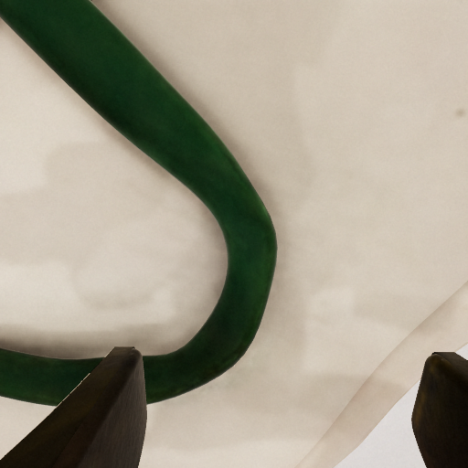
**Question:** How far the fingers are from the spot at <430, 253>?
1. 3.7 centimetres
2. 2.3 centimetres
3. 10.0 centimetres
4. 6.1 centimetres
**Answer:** 4. 6.1 centimetres

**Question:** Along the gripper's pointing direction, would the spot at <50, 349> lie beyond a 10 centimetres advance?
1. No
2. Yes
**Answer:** 1. No

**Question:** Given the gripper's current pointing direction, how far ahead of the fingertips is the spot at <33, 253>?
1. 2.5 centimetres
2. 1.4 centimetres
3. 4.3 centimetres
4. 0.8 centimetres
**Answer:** 3. 4.3 centimetres

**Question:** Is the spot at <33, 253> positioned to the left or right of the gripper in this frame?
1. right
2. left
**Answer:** 2. left

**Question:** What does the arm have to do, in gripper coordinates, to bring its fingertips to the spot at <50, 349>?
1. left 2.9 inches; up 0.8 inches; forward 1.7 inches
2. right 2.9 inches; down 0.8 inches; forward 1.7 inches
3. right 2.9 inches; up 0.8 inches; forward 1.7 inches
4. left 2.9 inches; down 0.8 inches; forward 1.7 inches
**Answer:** 4. left 2.9 inches; down 0.8 inches; forward 1.7 inches

